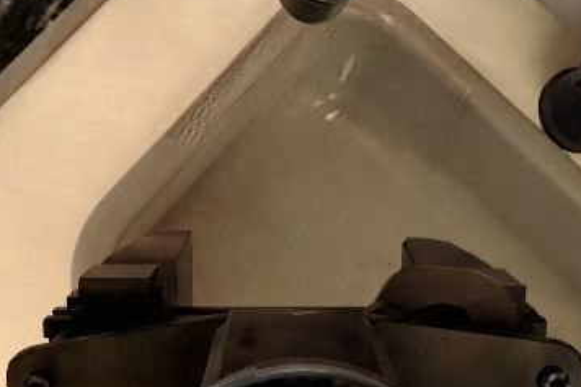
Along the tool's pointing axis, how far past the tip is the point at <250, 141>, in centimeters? 16.4 centimeters
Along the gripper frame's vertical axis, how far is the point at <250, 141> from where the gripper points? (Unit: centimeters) up by 2.0 centimeters
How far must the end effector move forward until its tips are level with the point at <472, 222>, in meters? 0.174 meters
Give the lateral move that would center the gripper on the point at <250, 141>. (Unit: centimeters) left by 1.8 centimeters
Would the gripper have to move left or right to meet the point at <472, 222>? right
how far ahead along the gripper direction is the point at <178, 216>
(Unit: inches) 5.7 inches
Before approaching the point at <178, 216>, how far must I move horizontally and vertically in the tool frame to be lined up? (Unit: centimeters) left by 4.9 centimeters; down by 1.2 centimeters
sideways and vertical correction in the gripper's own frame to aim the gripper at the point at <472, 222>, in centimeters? right by 8.9 centimeters; down by 2.0 centimeters
